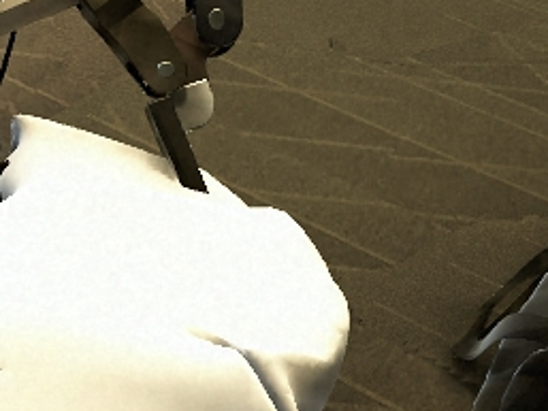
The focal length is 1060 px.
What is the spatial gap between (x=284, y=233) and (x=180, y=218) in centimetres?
2.8

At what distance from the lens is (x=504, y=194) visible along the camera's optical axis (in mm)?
1920

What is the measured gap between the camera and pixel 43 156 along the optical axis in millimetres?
285

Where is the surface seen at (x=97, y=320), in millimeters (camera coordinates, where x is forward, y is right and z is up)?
(214, -36, -23)

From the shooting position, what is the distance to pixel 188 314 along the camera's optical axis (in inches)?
8.95

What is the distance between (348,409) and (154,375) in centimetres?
130.0

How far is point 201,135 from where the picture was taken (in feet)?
6.462

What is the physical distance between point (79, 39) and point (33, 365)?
6.743ft

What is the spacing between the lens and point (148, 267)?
236 mm

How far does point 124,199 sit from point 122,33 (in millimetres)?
54

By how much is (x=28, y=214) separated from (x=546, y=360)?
1205 mm

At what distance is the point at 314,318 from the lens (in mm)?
240

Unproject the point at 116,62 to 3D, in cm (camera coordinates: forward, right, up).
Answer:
(214.0, -31.9, 28.8)

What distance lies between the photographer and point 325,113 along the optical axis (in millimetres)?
2070

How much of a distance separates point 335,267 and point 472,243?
0.253m

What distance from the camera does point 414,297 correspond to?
1.678 metres

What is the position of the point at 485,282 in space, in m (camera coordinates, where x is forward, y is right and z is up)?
(1.724, 0.343, -0.125)

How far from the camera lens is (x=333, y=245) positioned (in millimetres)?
1757
